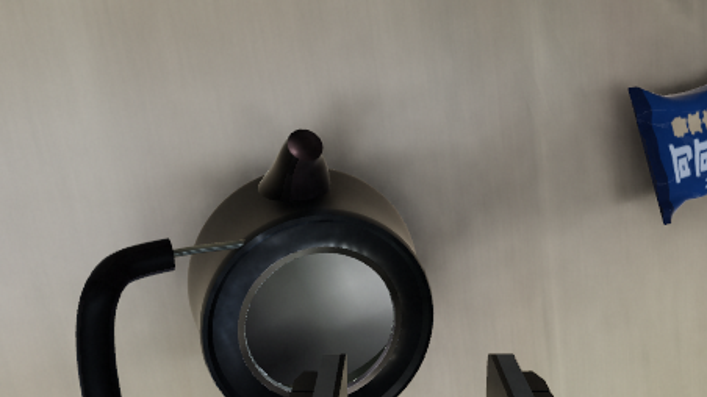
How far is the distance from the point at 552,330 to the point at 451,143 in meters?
0.11

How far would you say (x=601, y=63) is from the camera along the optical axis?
0.27 metres

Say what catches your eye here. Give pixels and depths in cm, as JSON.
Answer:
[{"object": "black teapot", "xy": [269, 293], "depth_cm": 25.2}]

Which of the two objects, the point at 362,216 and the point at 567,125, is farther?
the point at 567,125

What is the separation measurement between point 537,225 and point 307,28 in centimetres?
13.8

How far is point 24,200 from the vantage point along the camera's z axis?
0.24 meters

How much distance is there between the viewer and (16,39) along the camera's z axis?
22.9 cm

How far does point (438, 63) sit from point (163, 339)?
0.17m

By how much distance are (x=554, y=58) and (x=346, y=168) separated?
0.11 m

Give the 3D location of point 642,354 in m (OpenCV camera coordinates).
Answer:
(0.148, 0.080, 0.311)

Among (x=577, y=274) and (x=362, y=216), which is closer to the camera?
(x=362, y=216)

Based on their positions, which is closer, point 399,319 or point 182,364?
point 399,319

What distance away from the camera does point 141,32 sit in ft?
0.78

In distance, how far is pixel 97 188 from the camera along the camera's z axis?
0.24 metres

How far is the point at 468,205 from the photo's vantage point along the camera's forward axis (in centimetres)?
27.6

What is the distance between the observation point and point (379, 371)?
0.22 meters

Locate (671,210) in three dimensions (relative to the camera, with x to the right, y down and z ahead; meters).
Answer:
(0.141, 0.005, 0.265)

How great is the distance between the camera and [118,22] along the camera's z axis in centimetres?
23.4
